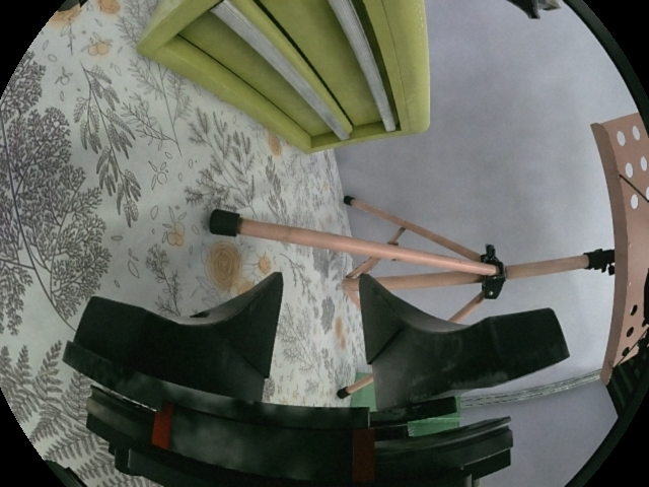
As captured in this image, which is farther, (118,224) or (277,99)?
(277,99)

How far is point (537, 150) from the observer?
334mm

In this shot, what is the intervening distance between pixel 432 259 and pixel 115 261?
0.246 metres

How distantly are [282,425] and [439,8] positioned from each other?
1.974ft

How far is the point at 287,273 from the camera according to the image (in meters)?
0.278

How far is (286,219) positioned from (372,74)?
7.26 inches

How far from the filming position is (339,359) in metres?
0.411

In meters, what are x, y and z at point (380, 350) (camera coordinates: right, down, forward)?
(0.025, 0.047, 0.098)

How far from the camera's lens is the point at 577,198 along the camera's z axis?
32.5 cm

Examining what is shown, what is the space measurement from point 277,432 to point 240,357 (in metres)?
0.066

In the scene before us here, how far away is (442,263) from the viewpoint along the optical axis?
8.62 inches

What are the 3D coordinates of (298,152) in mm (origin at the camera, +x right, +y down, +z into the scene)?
(-37, -129, 330)

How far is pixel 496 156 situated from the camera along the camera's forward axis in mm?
376

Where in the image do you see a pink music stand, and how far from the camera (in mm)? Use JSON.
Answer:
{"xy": [482, 268], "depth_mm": 236}

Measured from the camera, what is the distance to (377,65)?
169 millimetres

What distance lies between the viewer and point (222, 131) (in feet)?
0.622

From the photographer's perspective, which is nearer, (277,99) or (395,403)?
(395,403)

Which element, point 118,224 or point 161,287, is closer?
point 118,224
